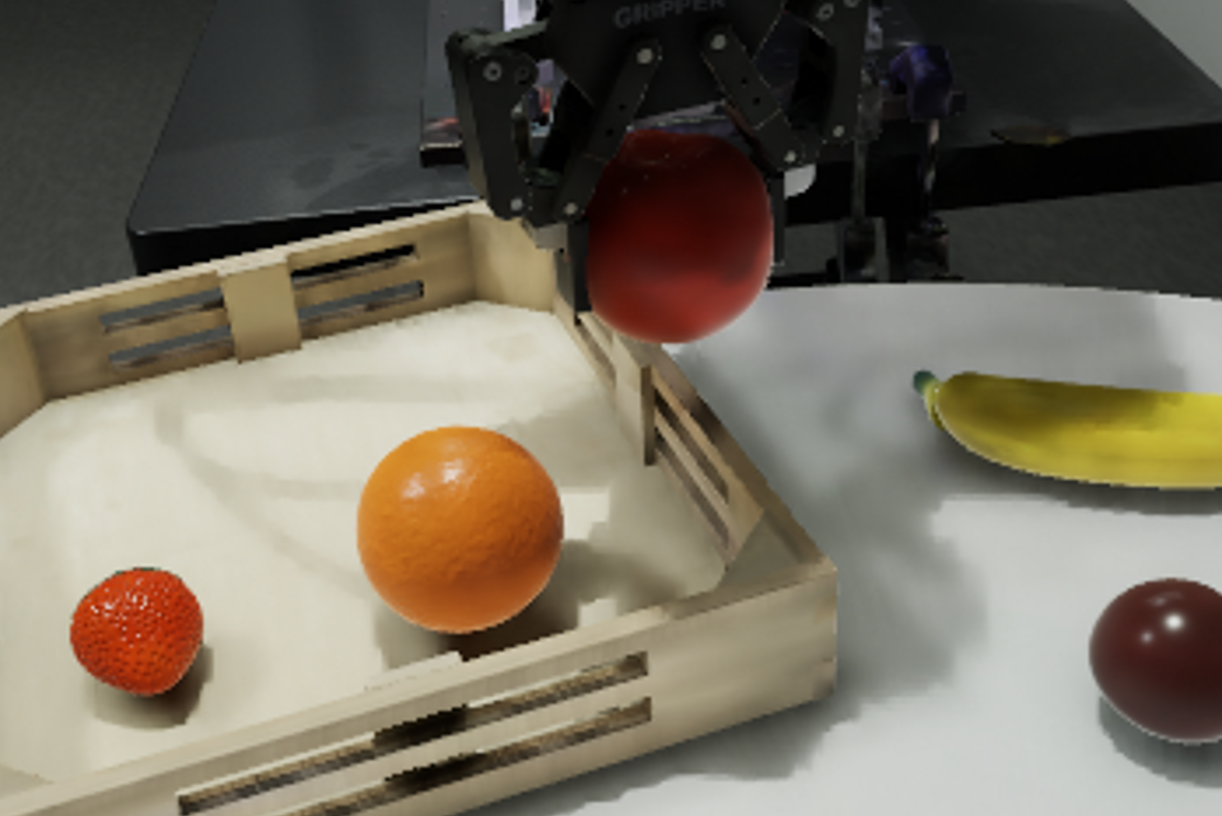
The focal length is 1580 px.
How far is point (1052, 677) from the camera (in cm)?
52.9
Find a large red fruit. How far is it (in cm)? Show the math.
Pixel: (667, 201)
Edge pixels: (679, 133), (679, 343)
Apparent size = 343 − 133 = 210 px
Physical size ≈ 7.3 cm
Depth = focal length × physical size / apparent size = 1580 × 7.3 / 210 = 54.9 cm
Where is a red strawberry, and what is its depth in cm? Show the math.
Pixel: (138, 642)
Edge pixels: (70, 630), (202, 630)
Apparent size = 202 − 70 = 132 px
Physical size ≈ 4.3 cm
Depth = focal length × physical size / apparent size = 1580 × 4.3 / 132 = 51.5 cm
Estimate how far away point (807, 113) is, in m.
0.552
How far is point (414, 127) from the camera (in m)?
0.932
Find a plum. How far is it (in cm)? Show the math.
Pixel: (1220, 663)
Edge pixels: (1179, 577), (1179, 742)
Apparent size = 742 − 577 = 165 px
Physical size ≈ 5.0 cm
Depth = focal length × physical size / apparent size = 1580 × 5.0 / 165 = 47.9 cm
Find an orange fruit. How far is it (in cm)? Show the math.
Pixel: (470, 555)
Edge pixels: (460, 423), (460, 633)
Apparent size = 633 − 423 = 210 px
Physical size ≈ 7.0 cm
Depth = focal length × physical size / apparent size = 1580 × 7.0 / 210 = 52.7 cm
